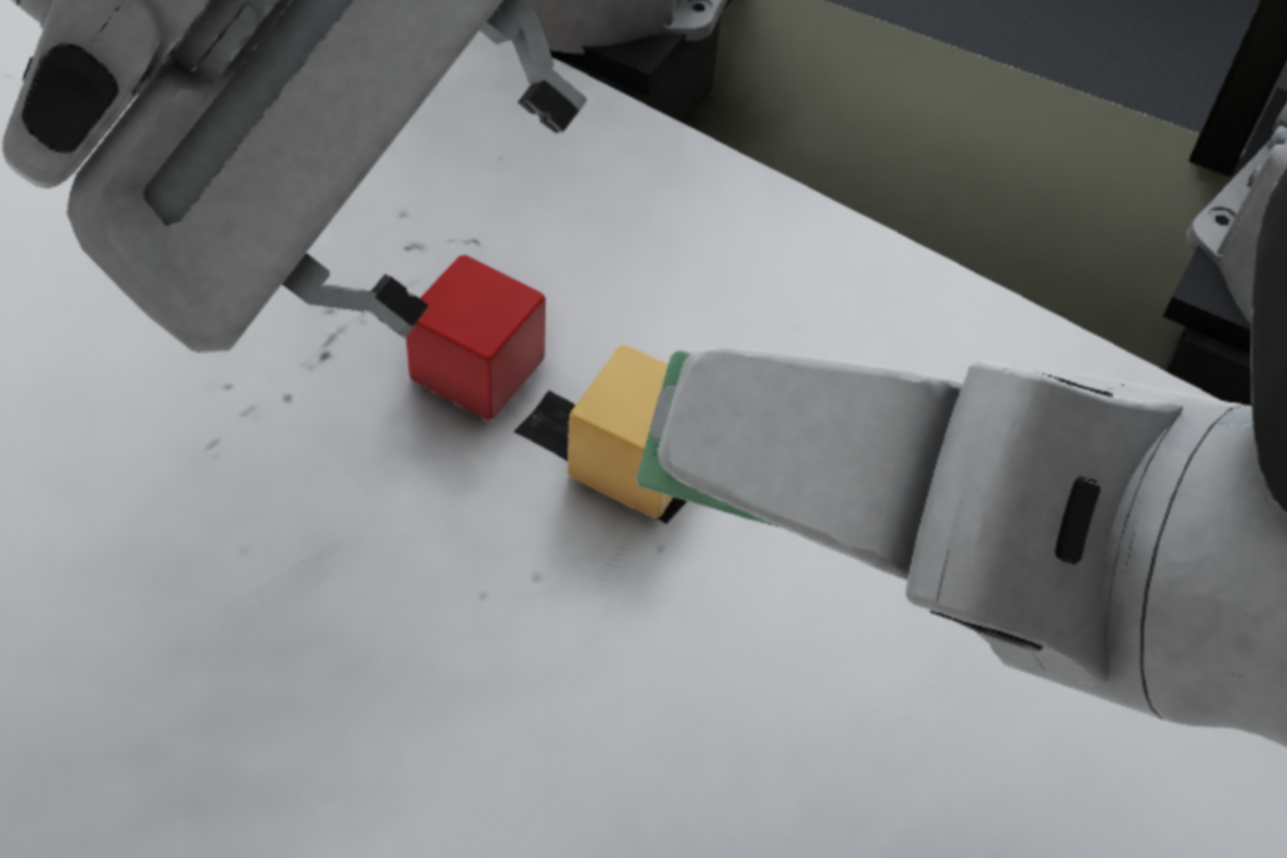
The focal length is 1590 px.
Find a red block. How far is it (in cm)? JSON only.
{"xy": [484, 341], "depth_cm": 70.2}
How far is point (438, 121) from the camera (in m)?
0.858
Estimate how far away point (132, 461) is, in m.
0.714
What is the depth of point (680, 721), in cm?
64.3
